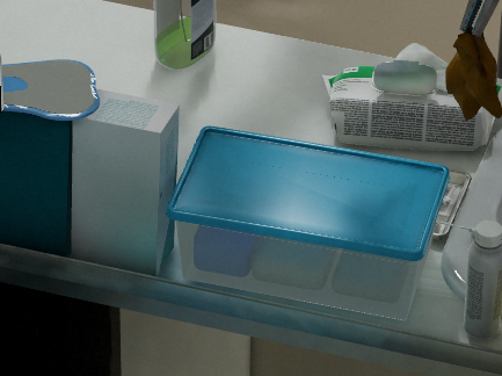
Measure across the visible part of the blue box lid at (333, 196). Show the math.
Real size ≈ 34.3 cm
Opposite edges: (182, 170), (437, 214)
Apparent size = √((437 − 182)² + (214 − 170)²) = 259 px
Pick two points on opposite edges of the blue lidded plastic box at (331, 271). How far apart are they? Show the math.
Real size ≈ 32.6 cm
Opposite edges: (182, 268), (421, 273)
Apparent size = √((421 − 182)² + (273 − 268)²) = 239 px
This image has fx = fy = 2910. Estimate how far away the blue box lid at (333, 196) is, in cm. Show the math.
Distance = focal length × real size ÷ apparent size = 2910 × 34.3 ÷ 259 = 385.4 cm
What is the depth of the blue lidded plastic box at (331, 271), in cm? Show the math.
Distance = focal length × real size ÷ apparent size = 2910 × 32.6 ÷ 239 = 396.9 cm
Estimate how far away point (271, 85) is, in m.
4.187
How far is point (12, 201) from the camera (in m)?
3.828
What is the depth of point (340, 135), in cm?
407.5
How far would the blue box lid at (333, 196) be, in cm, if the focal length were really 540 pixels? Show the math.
Distance = focal length × real size ÷ apparent size = 540 × 34.3 ÷ 259 = 71.5 cm
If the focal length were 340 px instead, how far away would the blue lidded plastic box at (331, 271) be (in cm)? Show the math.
Distance = focal length × real size ÷ apparent size = 340 × 32.6 ÷ 239 = 46.4 cm
